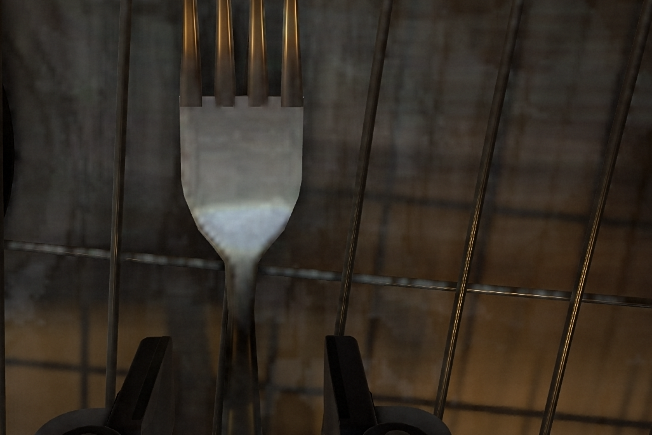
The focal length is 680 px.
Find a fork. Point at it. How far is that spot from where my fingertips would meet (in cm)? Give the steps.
Where the fingertips would meet: pixel (249, 375), depth ≈ 15.2 cm
Fork: pixel (230, 191), depth ≈ 14.3 cm
Forward = object depth − fingertip depth = 14.3 − 15.2 = -0.9 cm
Right of the fingertips ≈ -0.4 cm
Down from the fingertips ≈ -4.1 cm
Total distance = √(forward² + right² + down²) = √((-0.9)² + (-0.4)² + (-4.1)²) = 4.2 cm
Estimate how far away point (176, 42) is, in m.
0.177
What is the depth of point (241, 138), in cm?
14.4
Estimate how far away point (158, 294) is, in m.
0.195
